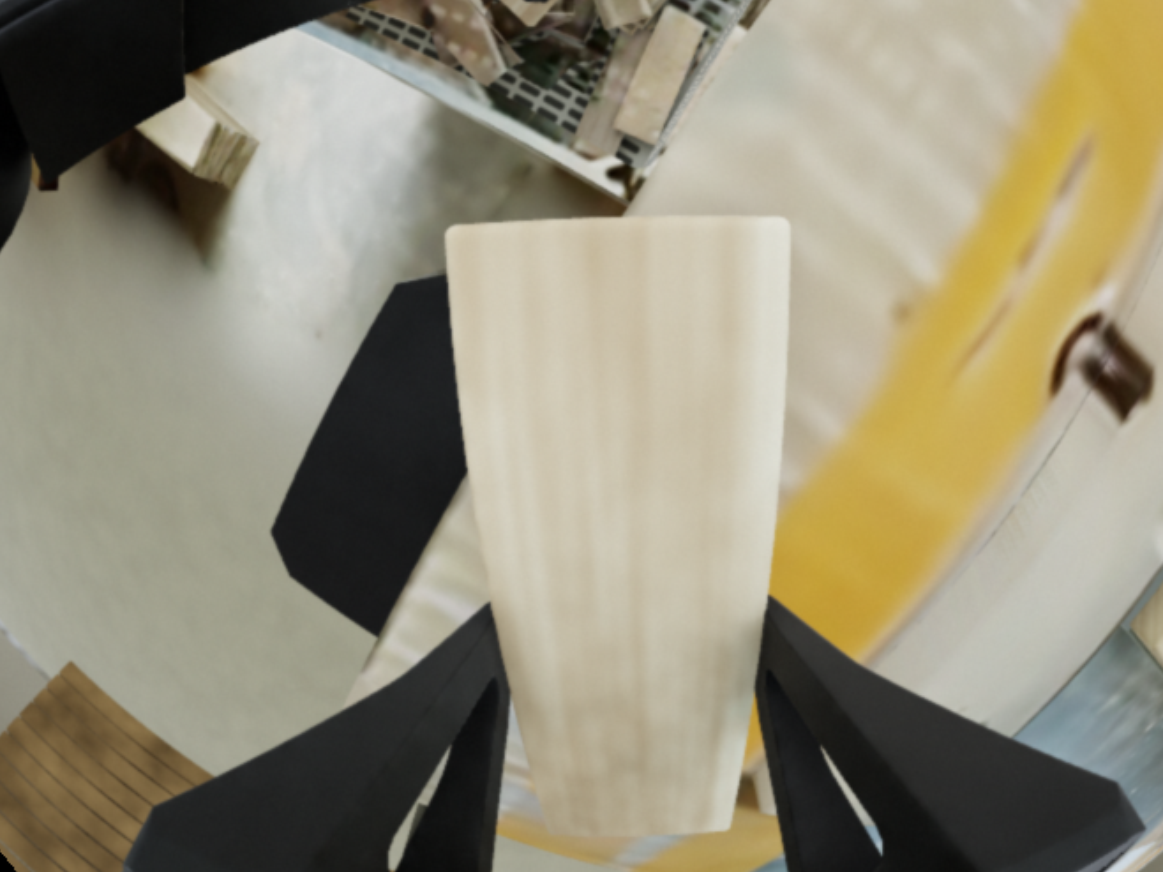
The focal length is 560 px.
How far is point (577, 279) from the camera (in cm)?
7.4
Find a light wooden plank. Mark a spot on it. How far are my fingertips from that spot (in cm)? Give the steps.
Where the fingertips would meet: at (629, 624), depth ~ 9.9 cm
Light wooden plank: at (664, 315), depth ~ 7.5 cm
Forward = object depth - fingertip depth = 7.5 - 9.9 = -2.4 cm
Right of the fingertips ~ 0.5 cm
Down from the fingertips ~ -5.7 cm
Total distance = sqrt(forward**2 + right**2 + down**2) = sqrt((-2.4)**2 + 0.5**2 + (-5.7)**2) = 6.2 cm
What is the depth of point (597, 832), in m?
0.106
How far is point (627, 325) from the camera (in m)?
0.076
